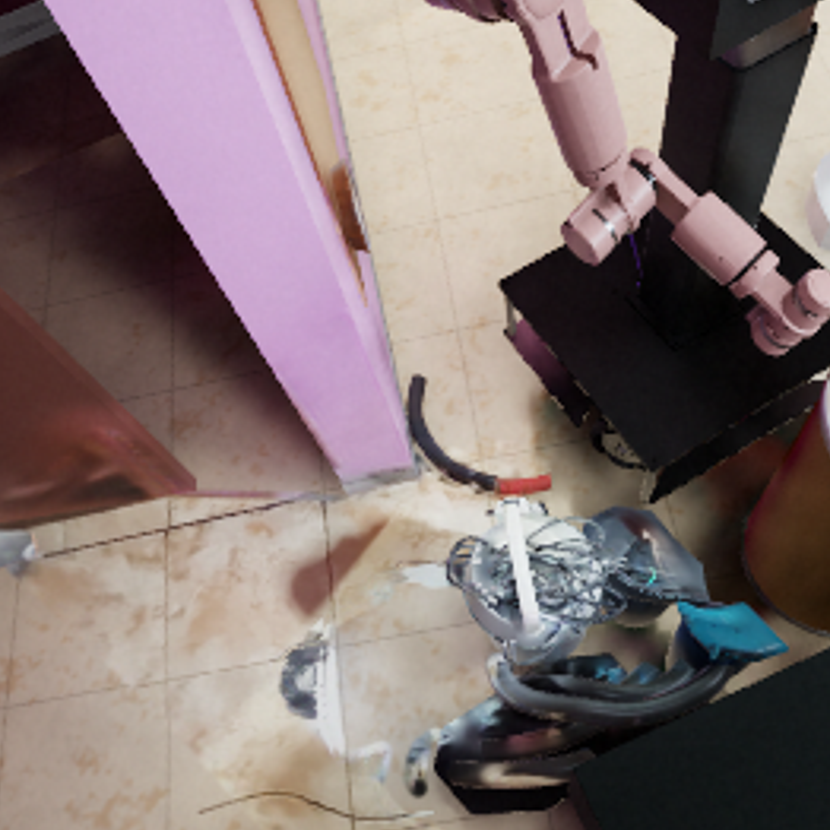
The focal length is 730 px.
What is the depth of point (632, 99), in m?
2.22
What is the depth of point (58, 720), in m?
1.70
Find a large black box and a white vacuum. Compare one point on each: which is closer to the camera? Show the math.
Large black box: at (774, 812), depth ≈ 87.4 cm
White vacuum: at (514, 619), depth ≈ 131.1 cm
Depths: 87.4 < 131.1
Answer: large black box
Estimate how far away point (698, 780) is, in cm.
89.8
